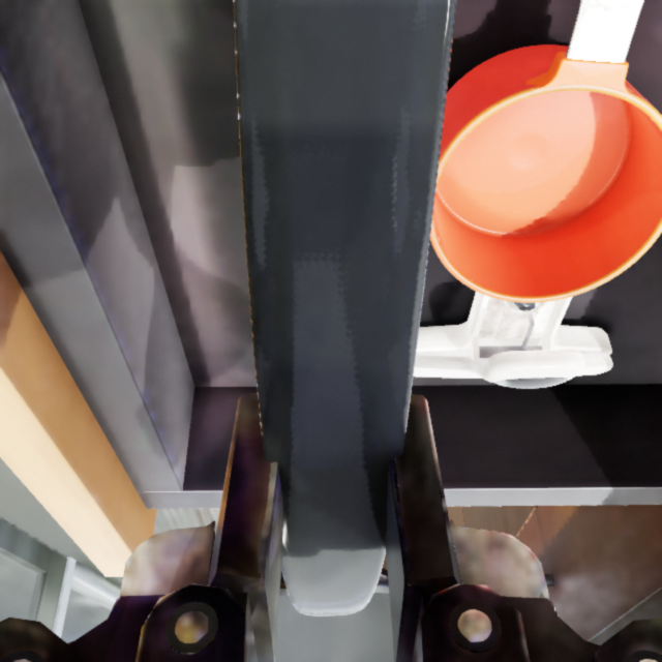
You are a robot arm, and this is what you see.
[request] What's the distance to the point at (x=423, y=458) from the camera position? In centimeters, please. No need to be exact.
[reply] 10 cm
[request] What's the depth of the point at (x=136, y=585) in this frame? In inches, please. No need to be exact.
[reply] 4 in
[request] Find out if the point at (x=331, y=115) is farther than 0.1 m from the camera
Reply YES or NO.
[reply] NO
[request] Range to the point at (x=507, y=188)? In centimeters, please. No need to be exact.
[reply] 21 cm
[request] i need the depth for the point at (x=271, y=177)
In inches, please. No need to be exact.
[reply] 3 in
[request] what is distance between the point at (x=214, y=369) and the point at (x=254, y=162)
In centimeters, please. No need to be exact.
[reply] 25 cm
